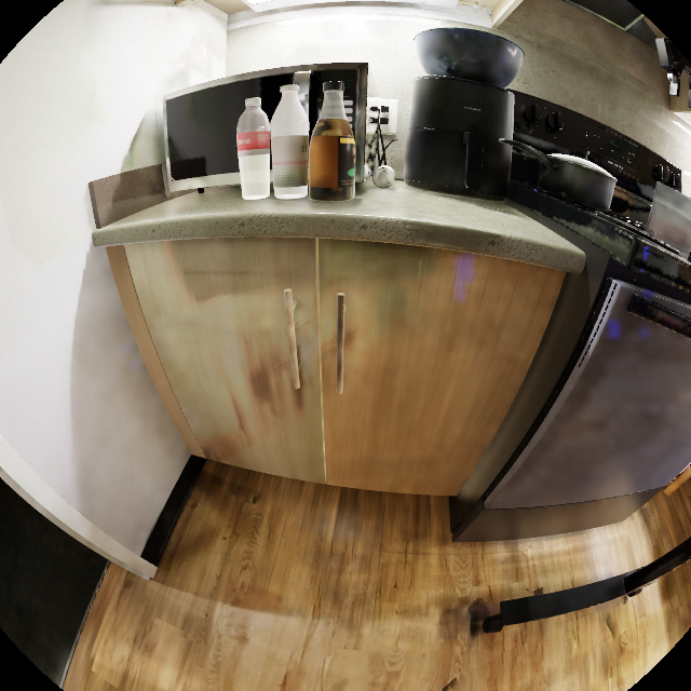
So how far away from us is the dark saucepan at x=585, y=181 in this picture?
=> 434 millimeters.
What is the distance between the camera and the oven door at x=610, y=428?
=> 412 millimeters.
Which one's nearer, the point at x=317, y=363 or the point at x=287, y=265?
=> The point at x=287, y=265.
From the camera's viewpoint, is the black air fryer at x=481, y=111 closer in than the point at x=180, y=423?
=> Yes.
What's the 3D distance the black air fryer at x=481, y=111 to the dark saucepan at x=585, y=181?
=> 269 millimeters.
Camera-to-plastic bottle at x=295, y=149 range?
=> 436 millimeters.
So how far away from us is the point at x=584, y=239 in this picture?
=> 344 millimeters.
